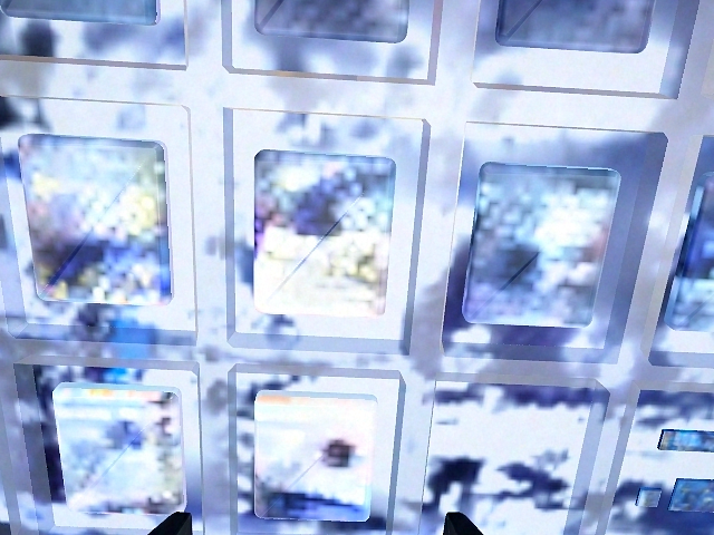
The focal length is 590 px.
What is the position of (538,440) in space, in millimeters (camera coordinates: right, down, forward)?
(41, 39, 133)

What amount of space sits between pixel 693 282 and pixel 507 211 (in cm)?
4.1

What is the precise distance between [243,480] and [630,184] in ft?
0.340

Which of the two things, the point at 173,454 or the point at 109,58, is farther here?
the point at 173,454

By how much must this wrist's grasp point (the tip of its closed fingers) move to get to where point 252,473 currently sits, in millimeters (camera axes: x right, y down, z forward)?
(-17, -2, 30)

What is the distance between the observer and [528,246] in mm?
114

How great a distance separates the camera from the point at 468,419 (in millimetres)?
131

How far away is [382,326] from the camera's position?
0.403 feet

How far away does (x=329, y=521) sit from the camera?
0.139 m

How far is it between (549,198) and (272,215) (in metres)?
0.052

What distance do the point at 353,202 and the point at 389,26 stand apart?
0.102 ft

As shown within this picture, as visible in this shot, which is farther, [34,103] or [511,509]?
[511,509]

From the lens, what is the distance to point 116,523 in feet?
0.454

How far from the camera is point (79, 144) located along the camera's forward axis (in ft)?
0.349

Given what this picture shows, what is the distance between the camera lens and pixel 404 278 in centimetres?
11.9

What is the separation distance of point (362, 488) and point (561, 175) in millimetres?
79

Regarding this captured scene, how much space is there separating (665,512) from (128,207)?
138 mm

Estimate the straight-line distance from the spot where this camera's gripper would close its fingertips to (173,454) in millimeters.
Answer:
41

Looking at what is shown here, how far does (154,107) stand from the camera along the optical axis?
108 mm

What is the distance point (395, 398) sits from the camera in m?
0.129

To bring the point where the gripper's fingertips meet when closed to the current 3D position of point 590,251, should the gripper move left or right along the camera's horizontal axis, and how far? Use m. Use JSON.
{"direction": "right", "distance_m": 0.052}

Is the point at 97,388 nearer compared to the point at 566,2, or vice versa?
the point at 566,2

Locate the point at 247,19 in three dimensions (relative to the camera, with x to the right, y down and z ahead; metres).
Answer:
(-0.019, -0.043, 0.103)

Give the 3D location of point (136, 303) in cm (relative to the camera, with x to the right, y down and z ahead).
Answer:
(-4.4, 0.7, 11.7)
